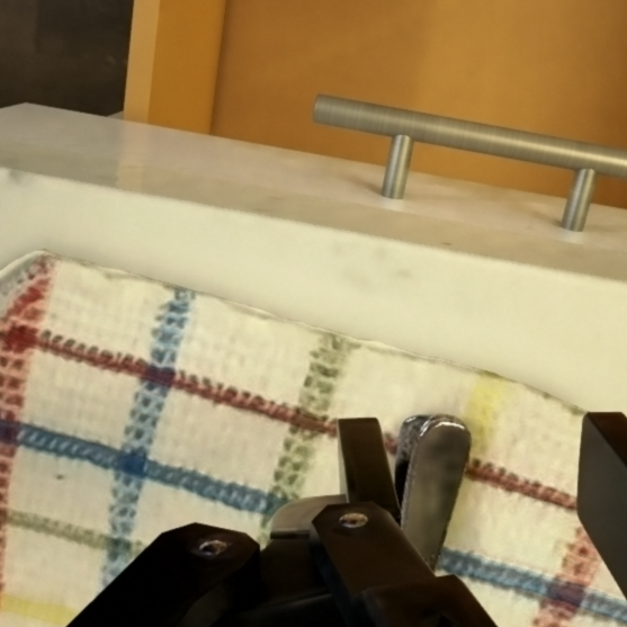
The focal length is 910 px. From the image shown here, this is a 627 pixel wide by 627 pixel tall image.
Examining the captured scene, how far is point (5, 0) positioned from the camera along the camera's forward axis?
112.6 cm

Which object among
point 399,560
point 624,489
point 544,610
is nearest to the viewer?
point 399,560

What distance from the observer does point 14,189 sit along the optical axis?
0.247m

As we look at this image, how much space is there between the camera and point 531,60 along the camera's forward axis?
2.120ft

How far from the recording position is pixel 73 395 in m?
0.262

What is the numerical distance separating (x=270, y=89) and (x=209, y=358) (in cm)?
45.3

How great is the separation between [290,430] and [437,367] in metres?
0.045

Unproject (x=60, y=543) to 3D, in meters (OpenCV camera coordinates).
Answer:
(-0.077, 0.069, 0.278)

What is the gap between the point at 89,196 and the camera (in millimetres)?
246

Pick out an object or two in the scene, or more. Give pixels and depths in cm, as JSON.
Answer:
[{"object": "spoon", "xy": [450, 447], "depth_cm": 24.7}]

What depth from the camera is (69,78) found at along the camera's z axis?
1.149 meters

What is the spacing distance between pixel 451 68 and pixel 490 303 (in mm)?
447

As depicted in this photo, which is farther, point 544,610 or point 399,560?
point 544,610

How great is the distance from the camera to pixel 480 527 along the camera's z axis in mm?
263

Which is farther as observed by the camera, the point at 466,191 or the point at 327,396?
the point at 466,191

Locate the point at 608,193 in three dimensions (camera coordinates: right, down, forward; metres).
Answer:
(0.219, -0.090, 0.671)

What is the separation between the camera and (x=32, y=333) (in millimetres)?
256

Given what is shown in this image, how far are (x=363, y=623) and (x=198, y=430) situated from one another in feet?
0.546
